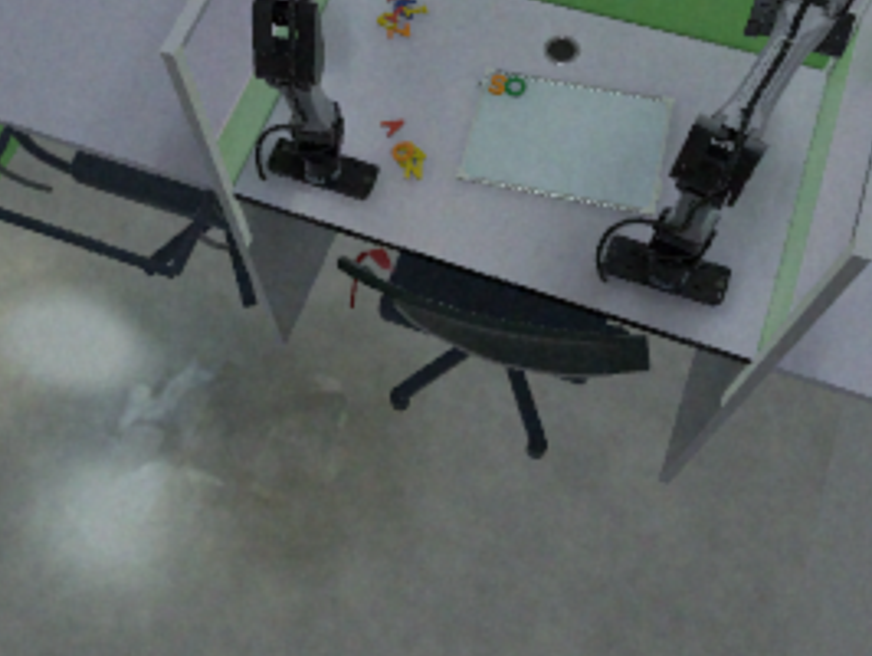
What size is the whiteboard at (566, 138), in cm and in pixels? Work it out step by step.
Real size: about 34.1 cm
Edge pixels: (472, 121), (661, 157)
Size in pixels = sqrt((661 - 472)^2 + (157 - 121)^2) = 192 px
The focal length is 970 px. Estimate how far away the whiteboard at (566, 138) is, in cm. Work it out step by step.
Depth = focal length * real size / size in pixels = 970 * 34.1 / 192 = 172.3 cm
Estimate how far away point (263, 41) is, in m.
1.367
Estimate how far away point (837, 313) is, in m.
1.585
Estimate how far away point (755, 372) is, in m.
1.573
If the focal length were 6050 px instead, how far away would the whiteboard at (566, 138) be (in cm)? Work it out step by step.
Depth = focal length * real size / size in pixels = 6050 * 34.1 / 192 = 1074.5 cm
